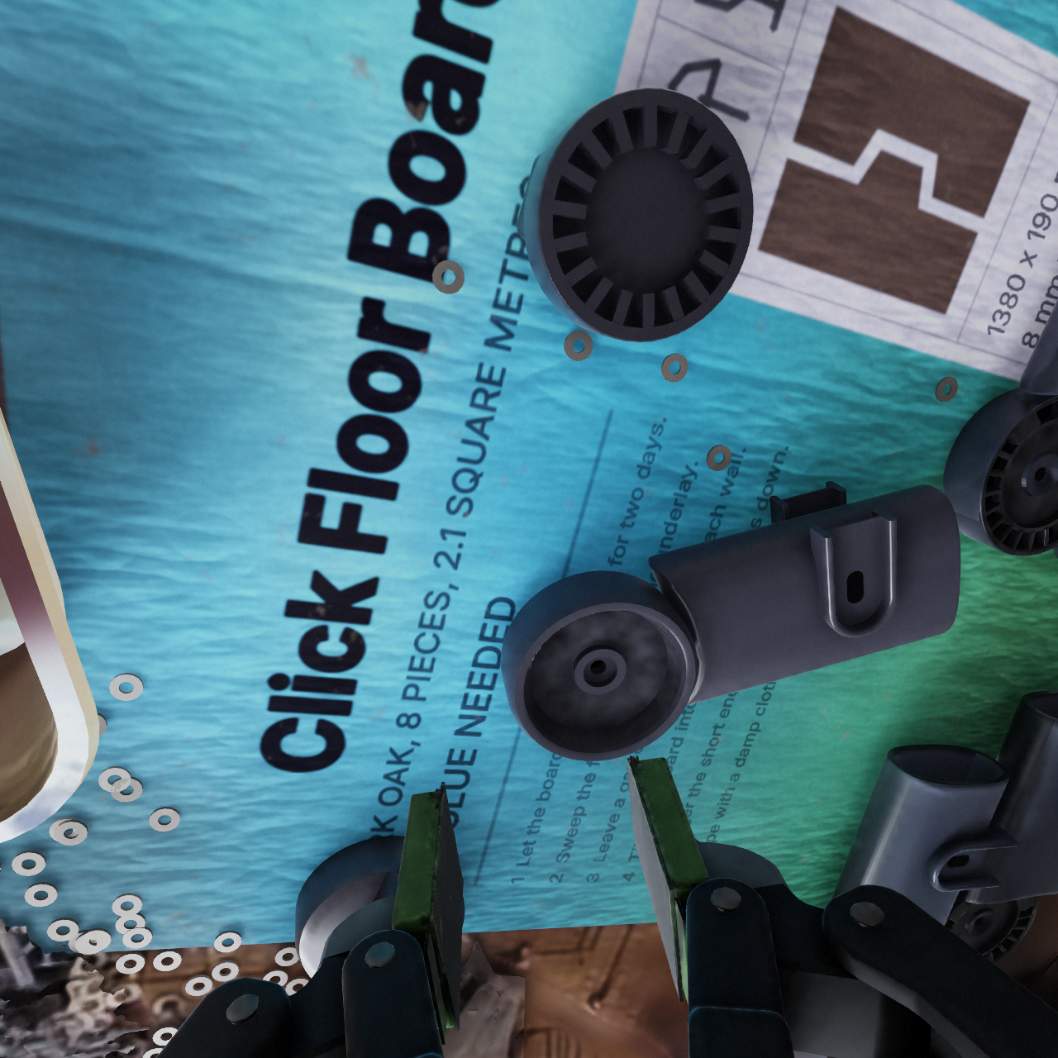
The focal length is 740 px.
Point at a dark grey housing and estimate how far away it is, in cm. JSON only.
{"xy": [880, 567], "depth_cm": 24.8}
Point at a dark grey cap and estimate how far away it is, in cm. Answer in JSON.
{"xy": [667, 188], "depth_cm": 19.8}
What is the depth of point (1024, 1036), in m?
0.085
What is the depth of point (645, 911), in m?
0.329
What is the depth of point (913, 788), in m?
0.306
